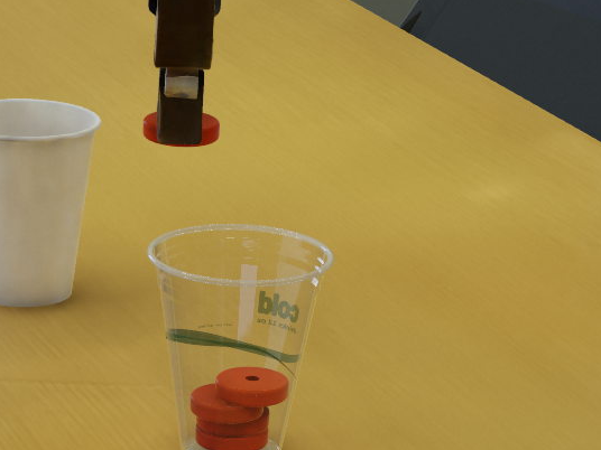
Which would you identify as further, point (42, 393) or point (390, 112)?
point (390, 112)

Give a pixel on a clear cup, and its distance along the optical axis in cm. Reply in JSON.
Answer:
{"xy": [218, 362], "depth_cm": 136.0}

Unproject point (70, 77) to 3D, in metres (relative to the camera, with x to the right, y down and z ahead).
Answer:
(-0.183, -0.117, 2.161)

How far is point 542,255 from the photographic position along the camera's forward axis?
5.805ft

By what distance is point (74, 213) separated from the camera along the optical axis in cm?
161.3

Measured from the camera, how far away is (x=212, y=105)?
2099 mm

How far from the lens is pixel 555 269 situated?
5.719 ft

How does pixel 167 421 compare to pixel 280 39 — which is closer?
pixel 167 421

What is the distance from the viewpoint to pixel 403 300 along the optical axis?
65.59 inches

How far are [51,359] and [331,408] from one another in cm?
16.7

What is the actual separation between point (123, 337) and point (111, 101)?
548 mm

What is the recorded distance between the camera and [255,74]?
220.4 cm

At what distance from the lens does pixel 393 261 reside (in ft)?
5.713

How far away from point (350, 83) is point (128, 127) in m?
0.239

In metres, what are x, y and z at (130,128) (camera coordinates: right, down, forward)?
(-0.126, -0.072, 2.023)

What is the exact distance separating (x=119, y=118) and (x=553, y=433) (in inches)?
26.61

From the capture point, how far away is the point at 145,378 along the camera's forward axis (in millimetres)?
1510

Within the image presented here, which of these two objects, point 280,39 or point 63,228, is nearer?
point 63,228

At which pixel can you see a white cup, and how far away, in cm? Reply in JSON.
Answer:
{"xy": [22, 227], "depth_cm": 159.7}
